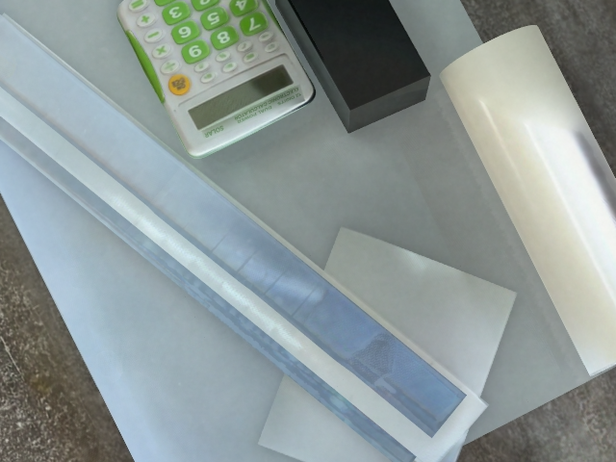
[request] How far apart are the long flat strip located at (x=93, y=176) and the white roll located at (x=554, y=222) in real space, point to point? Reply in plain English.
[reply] The distance is about 0.36 m.
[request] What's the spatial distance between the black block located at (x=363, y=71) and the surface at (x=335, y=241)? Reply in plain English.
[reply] Approximately 0.15 m.
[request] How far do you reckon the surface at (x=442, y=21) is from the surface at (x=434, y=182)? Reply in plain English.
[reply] 0.13 m
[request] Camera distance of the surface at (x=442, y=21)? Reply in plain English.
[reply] 1.70 m, roughly.
